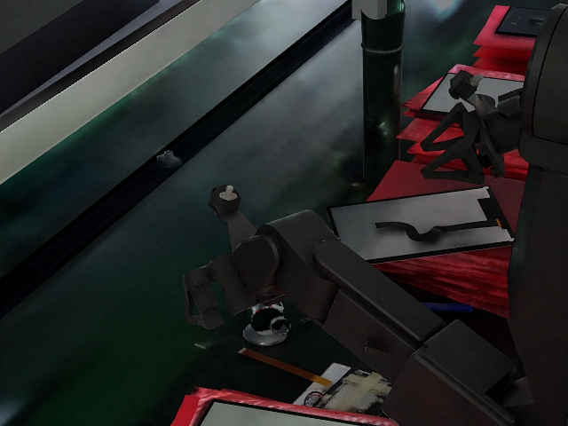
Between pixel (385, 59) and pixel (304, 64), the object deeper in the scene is pixel (304, 64).
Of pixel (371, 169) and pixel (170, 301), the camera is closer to pixel (170, 301).
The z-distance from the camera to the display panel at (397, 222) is 6 feet.
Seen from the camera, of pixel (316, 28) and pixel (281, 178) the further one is pixel (316, 28).
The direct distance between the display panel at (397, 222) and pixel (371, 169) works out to 1 foot.
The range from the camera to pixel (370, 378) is 5 feet.
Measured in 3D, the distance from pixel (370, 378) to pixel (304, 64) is 3 feet.
